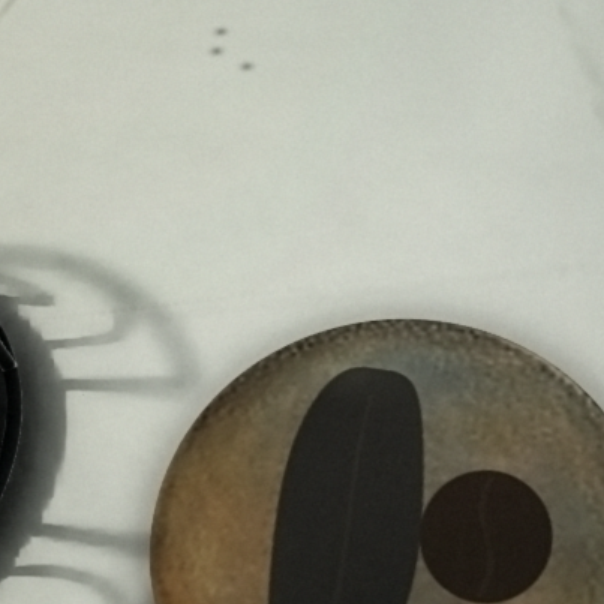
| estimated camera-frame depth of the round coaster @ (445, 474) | 20.7 cm |
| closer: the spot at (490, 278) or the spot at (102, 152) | the spot at (490, 278) |
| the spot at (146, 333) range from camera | 24.7 cm |
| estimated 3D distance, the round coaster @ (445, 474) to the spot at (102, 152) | 13.7 cm |
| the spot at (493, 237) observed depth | 25.4 cm |
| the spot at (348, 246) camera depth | 25.7 cm |
